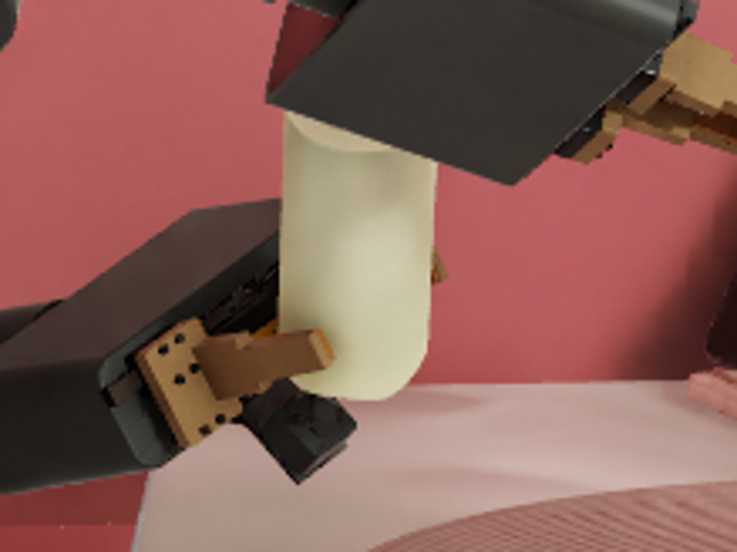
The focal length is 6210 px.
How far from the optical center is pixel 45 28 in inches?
102.14

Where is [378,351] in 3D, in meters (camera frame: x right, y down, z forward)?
(0.003, 0.026, 2.135)

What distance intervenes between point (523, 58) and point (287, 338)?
0.734ft

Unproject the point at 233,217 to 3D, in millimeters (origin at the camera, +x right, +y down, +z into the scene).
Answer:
(-49, -21, 2260)

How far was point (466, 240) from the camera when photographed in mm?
2608

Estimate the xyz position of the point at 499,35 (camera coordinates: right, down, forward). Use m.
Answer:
(0.041, -0.075, 1.932)

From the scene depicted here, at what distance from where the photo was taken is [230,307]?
219.0cm

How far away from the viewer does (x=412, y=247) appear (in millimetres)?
2115

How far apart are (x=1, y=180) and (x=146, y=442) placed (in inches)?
17.99

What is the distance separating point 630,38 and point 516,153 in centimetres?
9.8

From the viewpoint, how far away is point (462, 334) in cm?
261.5

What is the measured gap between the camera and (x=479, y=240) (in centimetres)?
260.8

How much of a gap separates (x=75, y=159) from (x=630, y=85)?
682 mm

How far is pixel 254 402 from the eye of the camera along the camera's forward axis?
221.3cm

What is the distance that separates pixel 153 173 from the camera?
2605 millimetres

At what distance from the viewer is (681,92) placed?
1.968 metres
